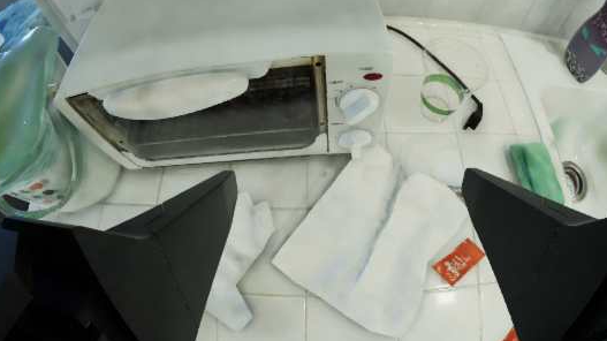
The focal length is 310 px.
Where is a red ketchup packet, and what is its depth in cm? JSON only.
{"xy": [460, 259], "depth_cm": 35.1}
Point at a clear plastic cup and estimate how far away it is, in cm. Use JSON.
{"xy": [448, 88], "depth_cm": 34.3}
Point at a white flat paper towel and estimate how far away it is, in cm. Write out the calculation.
Location: (344, 251)
Opposite edges: (332, 306), (420, 173)
Size in pixels = √((420 - 332)² + (306 - 173)²) = 159 px
Physical size ≈ 19.2 cm
Distance = focal length · physical size / size in pixels = 310 · 19.2 / 159 = 37.4 cm
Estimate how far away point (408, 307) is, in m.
0.33
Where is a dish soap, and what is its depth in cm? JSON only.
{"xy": [596, 37], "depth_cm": 38.6}
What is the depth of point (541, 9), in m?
0.46
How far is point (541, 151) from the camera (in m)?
0.40
